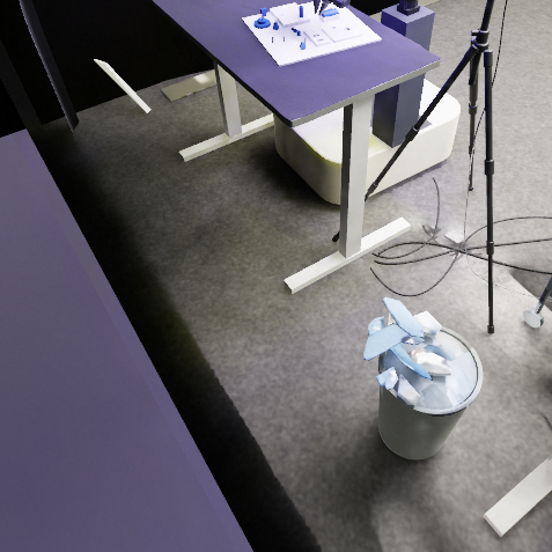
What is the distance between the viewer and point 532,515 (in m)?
1.614

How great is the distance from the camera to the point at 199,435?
1.848 m

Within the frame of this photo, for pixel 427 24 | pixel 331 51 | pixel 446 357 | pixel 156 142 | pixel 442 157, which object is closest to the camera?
pixel 446 357

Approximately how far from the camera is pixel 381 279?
220.9 cm

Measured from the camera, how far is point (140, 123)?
303.7cm

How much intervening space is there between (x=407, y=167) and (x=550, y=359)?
1.063m

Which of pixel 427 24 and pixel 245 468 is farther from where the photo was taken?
pixel 427 24

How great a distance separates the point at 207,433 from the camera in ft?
6.073

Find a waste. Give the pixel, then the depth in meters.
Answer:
(381, 337), 1.475 meters

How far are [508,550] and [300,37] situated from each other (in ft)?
5.794

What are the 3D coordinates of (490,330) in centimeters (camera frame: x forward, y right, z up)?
(199.1, 81.6, -20.6)

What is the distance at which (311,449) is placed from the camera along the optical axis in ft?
5.869

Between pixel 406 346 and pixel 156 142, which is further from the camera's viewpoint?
pixel 156 142

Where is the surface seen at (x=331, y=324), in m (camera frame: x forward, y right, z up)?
(2.088, 0.220, -0.191)

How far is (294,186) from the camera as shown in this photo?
260.6cm

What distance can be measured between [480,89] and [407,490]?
237.2 centimetres

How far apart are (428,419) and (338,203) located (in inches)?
49.12

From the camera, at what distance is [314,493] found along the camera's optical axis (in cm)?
170.2

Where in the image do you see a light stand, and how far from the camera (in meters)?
[470,56], 1.558 meters
